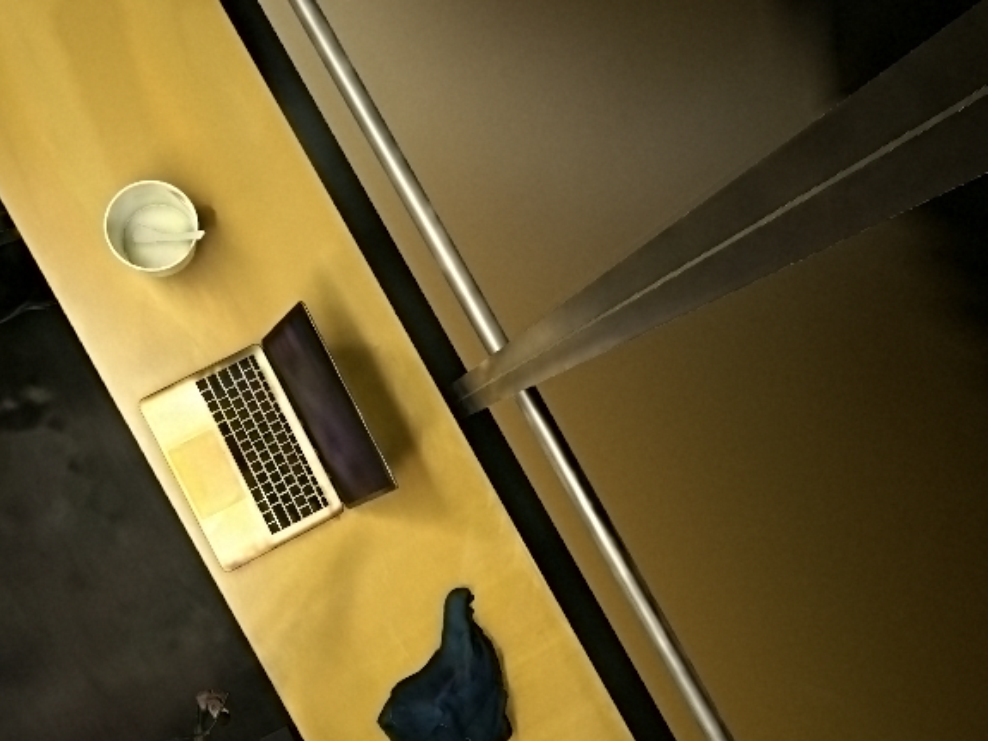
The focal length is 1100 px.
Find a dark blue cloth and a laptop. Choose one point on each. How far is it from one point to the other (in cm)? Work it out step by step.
Dark blue cloth: at (439, 698), depth ≈ 170.3 cm
Laptop: at (207, 427), depth ≈ 173.1 cm
Offset in the image plane ≈ 55.5 cm
Depth offset = 173.1 - 170.3 = 2.8 cm
Total distance = √(offset in the image plane² + depth offset²) = √(55.5² + 2.8²) = 55.6 cm
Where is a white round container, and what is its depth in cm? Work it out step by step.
Position in the image: (140, 205)
Edge pixels: (151, 180), (151, 274)
Span in the image = 274 - 180 = 94 px
Physical span ≈ 14.5 cm
Distance = focal length · physical span / span in the image = 1100 · 14.5 / 94 = 169.7 cm
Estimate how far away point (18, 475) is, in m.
2.419
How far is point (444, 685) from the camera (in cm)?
172.1
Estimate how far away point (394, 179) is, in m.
1.628
